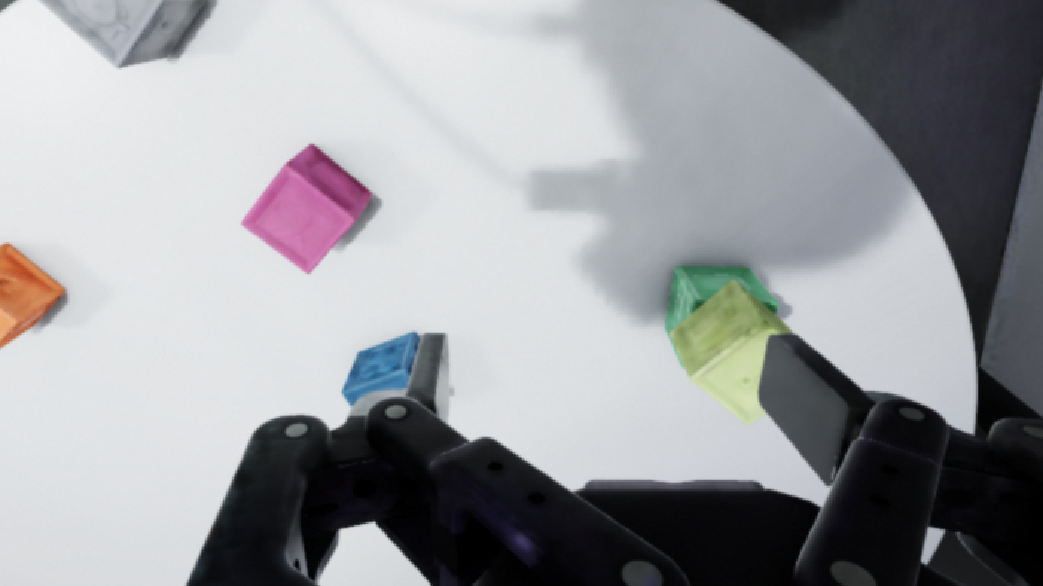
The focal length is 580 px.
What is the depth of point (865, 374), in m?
0.46
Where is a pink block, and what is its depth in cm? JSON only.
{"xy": [332, 203], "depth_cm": 36.3}
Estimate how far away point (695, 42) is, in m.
0.36
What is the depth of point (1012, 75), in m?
1.02
